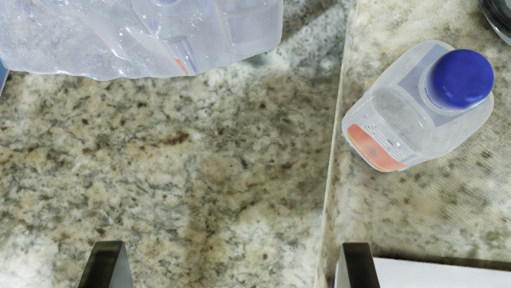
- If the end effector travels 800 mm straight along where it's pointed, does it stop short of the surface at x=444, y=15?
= no
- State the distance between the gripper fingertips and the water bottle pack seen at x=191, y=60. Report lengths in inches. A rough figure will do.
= 15
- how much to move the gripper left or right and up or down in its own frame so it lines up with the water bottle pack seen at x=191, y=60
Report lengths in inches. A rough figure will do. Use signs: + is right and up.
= -2, -3
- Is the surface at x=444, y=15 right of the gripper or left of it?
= right
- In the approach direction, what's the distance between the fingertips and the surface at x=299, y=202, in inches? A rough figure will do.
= 13
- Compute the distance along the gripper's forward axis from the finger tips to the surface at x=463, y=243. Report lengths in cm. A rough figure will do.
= 21
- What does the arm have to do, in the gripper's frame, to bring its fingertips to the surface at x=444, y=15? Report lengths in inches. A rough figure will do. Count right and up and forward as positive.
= +7, -1, +13
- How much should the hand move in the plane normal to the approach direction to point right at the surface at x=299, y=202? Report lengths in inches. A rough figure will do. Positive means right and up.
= +2, -9
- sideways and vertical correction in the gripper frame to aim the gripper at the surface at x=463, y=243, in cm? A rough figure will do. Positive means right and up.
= +18, -18
